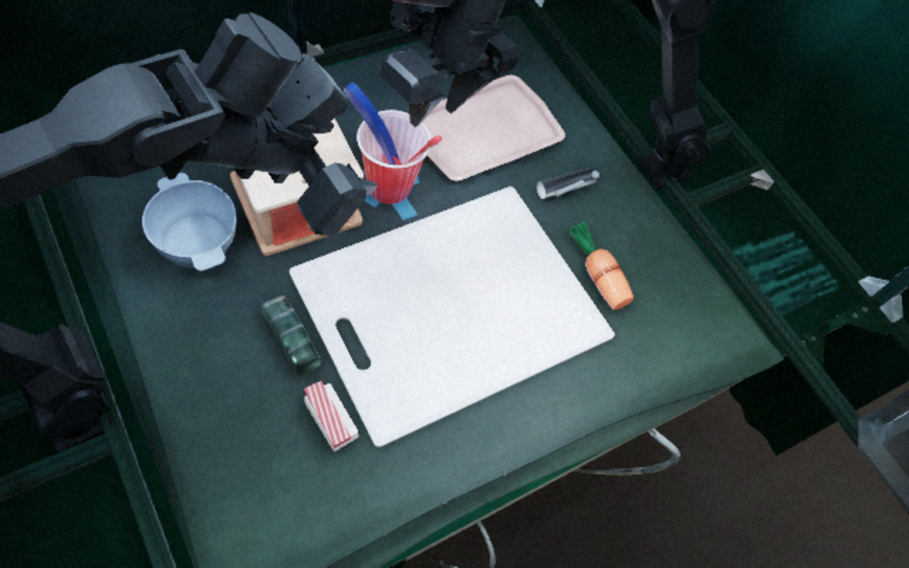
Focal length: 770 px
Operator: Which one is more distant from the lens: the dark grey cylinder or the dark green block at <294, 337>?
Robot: dark grey cylinder
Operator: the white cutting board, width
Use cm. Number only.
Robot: 36.3
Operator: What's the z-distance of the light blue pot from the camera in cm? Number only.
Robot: 107.0
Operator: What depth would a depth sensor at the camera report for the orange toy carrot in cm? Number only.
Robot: 107.0
